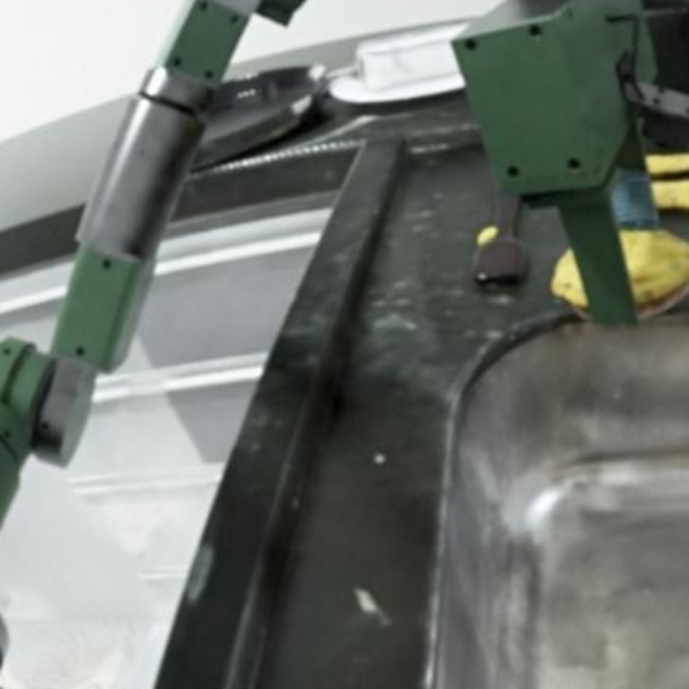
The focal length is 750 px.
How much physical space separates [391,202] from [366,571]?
0.398 m

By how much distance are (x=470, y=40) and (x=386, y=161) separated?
44.1cm

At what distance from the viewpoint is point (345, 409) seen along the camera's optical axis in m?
0.444

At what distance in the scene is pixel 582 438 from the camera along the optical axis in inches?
20.71

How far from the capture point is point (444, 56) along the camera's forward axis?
2.624 feet

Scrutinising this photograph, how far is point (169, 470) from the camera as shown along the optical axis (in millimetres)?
1177

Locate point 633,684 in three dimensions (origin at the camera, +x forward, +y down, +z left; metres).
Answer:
(0.418, 0.217, -0.182)

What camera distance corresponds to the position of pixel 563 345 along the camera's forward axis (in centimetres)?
47.8

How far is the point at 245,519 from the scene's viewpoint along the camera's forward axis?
1.201 ft

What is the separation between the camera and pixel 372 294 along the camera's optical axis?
54.4cm

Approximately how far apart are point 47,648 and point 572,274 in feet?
5.131

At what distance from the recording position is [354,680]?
0.295 metres

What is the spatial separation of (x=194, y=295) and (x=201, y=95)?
44.3 centimetres

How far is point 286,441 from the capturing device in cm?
40.6

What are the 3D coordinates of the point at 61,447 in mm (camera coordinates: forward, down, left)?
(551, 70, 220)

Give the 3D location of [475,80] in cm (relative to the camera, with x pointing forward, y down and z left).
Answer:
(27.6, -10.3, -4.6)
